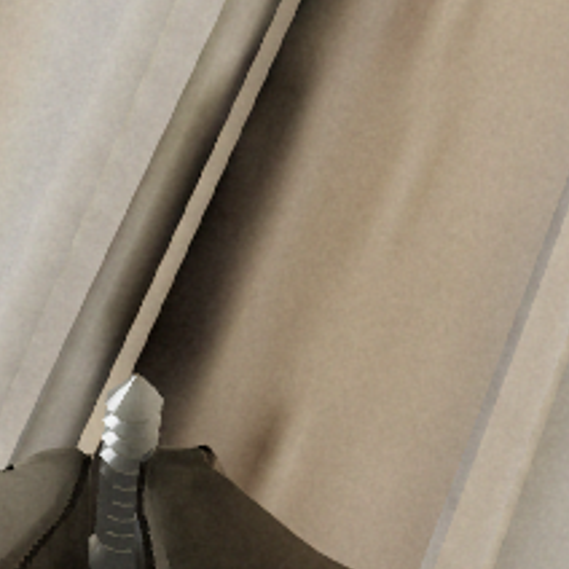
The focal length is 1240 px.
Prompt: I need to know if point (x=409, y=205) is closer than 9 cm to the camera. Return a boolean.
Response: False

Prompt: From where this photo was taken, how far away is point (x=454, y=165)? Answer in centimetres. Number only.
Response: 13.6

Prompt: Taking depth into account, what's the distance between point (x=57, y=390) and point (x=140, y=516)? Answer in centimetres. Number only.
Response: 6.3

